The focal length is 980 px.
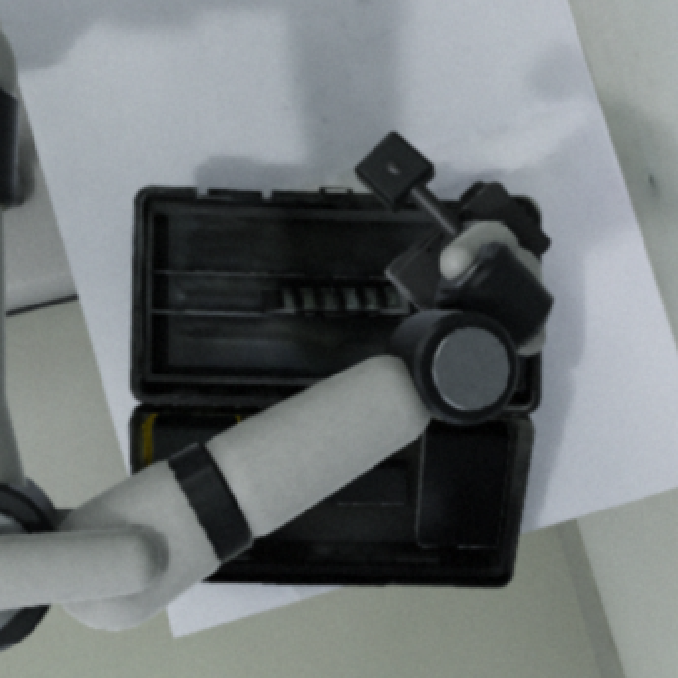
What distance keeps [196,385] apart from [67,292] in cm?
69.6

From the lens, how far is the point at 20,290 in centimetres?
156.8

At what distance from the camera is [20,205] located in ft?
5.120

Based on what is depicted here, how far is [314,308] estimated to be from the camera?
36.41 inches

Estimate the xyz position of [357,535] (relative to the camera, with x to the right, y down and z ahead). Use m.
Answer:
(0.019, 0.206, 1.060)

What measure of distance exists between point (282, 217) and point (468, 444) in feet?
0.942

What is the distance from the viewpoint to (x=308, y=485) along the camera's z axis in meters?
0.538

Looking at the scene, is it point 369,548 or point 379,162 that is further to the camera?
point 369,548

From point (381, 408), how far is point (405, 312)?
423 millimetres

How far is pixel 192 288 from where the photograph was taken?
0.968m

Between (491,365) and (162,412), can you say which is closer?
(491,365)

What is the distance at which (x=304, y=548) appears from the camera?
1052 mm

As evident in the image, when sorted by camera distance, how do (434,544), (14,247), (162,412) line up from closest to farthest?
(162,412) < (434,544) < (14,247)

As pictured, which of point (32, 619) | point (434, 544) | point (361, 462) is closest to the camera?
point (32, 619)

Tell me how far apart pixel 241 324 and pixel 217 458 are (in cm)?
44.8

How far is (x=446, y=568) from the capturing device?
1052 mm

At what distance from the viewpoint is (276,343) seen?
3.205 feet

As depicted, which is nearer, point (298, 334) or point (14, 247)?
point (298, 334)

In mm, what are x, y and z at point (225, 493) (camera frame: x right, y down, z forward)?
(-60, 81, 521)

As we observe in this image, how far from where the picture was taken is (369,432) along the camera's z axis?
546mm

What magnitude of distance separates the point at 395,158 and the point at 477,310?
15.0 centimetres

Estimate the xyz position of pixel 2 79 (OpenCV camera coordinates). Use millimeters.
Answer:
(-180, -138, 503)

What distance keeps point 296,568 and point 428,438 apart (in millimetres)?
204
